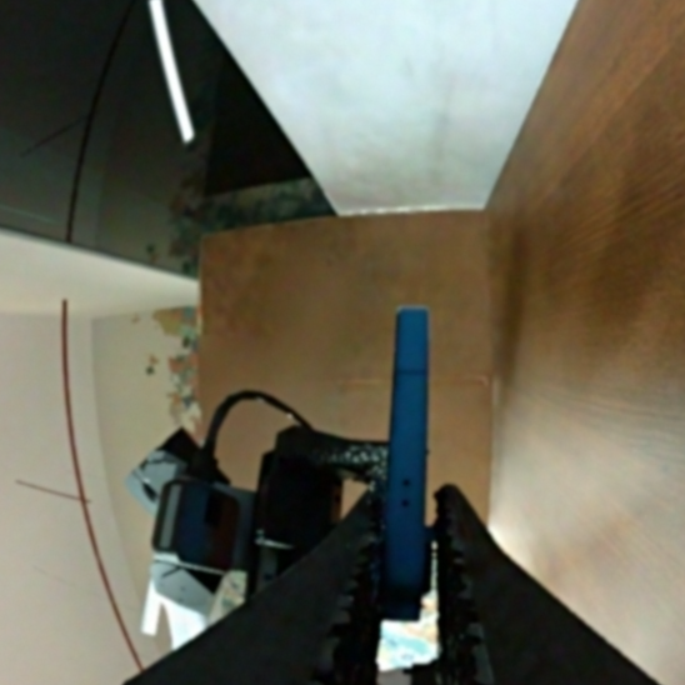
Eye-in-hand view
Query: From where this photo was taken, how far away is the phone at 409,393? In millimetres, please.
Result: about 79mm
Query: Farther one, the point at 45,150 or the point at 600,568?
Result: the point at 45,150
Query: How far is the point at 541,416 from where the picture was taken? In millimetres, please.
Result: about 478mm
Query: camera to the point at 650,549 distance pls
In millimetres, please.
Result: about 185mm
Query: Which of these is closer to the viewer: the point at 583,469 or the point at 176,528?
Result: the point at 176,528
Query: depth of the point at 69,88
In millimetres, please.
Result: about 387mm
